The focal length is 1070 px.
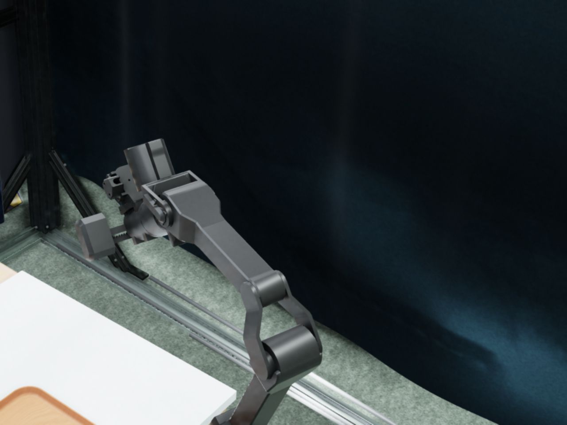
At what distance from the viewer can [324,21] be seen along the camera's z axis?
2393mm

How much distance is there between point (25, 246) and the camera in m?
3.049

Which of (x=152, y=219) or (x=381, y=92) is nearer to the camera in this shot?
(x=152, y=219)

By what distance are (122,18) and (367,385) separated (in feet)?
3.829

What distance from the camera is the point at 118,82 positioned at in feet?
9.908

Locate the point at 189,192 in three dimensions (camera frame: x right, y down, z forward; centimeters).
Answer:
(-12.3, -2.7, 140.3)

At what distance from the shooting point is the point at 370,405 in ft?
8.733

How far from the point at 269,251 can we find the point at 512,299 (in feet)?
2.406

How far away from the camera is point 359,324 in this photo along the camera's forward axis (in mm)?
2793

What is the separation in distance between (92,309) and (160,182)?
1.505m

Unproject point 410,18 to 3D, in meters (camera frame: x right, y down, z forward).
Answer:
(0.262, -0.400, 2.196)

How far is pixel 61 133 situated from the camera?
128.94 inches

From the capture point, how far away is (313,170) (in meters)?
2.671

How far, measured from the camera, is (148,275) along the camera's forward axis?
295.1 centimetres

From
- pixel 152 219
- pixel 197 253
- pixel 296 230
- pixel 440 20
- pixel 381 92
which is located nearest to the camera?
pixel 152 219

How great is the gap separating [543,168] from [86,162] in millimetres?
1617

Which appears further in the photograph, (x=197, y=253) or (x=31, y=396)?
(x=197, y=253)

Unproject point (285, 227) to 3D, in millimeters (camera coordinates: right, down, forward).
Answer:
(6, 40, 2817)

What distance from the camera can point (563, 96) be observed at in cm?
208.0

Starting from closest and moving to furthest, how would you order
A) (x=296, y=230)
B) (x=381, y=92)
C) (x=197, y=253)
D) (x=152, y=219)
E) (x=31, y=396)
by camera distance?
(x=152, y=219) < (x=31, y=396) < (x=381, y=92) < (x=296, y=230) < (x=197, y=253)

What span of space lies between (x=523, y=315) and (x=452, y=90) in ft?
1.811

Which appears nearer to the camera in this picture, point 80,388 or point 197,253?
point 80,388

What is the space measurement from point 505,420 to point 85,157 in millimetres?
1515
